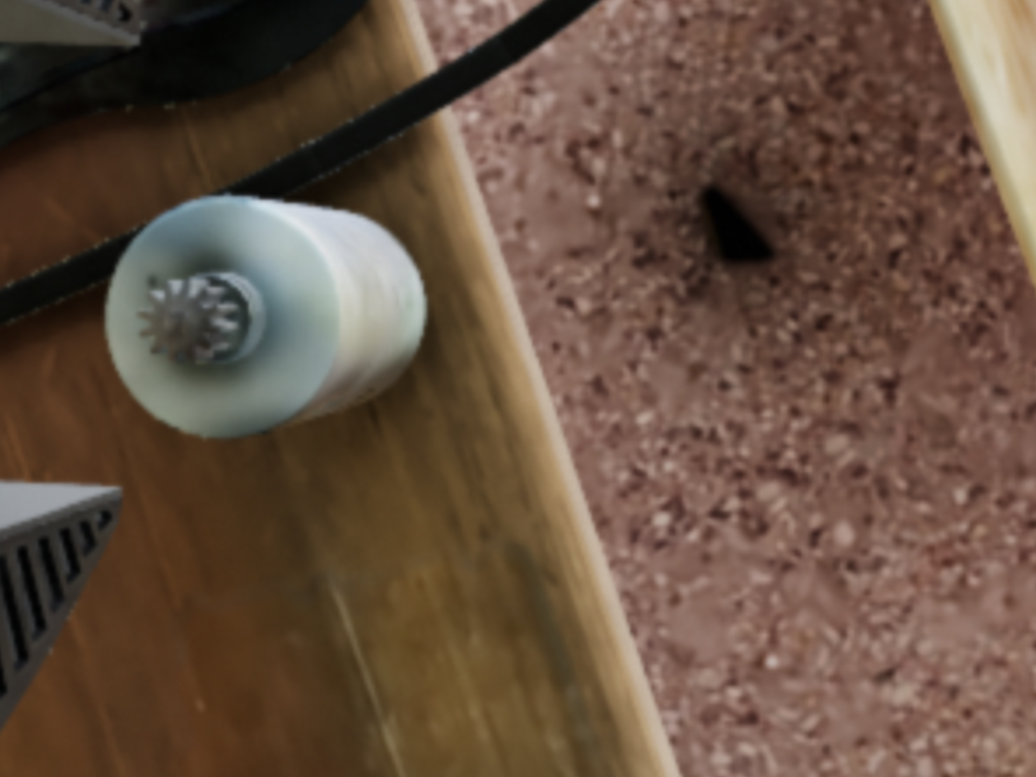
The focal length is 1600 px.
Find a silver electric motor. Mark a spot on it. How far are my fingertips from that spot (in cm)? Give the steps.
Where the fingertips would meet: at (38, 262), depth: about 20.3 cm
Silver electric motor: at (260, 278), depth: about 23.2 cm
Forward = object depth - fingertip depth = 23.2 - 20.3 = 2.9 cm
Right of the fingertips: about 2.1 cm
Down from the fingertips: about 0.3 cm
Distance = sqrt(forward^2 + right^2 + down^2) = sqrt(2.9^2 + 2.1^2 + 0.3^2) = 3.6 cm
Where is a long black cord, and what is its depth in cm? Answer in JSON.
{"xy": [449, 78], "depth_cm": 29.0}
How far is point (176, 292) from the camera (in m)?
0.216
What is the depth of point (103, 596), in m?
0.297
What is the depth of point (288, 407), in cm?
23.2
